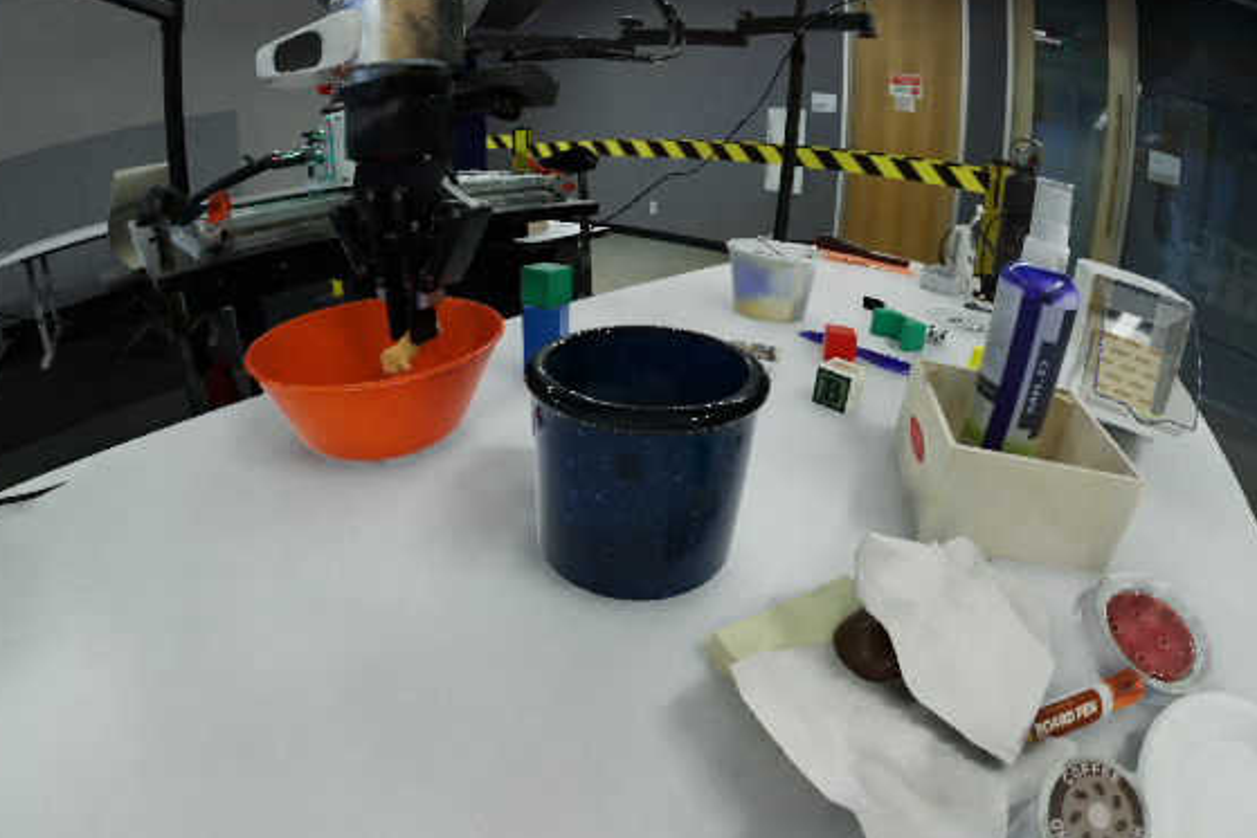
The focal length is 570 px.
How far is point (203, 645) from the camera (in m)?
0.20
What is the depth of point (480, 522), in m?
0.29
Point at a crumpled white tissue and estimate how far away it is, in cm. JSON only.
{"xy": [968, 764], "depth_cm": 12.4}
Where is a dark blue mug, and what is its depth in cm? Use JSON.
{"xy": [637, 529], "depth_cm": 21.7}
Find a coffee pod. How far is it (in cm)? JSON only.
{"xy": [1062, 812], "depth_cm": 8.7}
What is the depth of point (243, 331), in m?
1.40
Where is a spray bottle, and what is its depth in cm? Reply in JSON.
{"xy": [1017, 360], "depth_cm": 24.6}
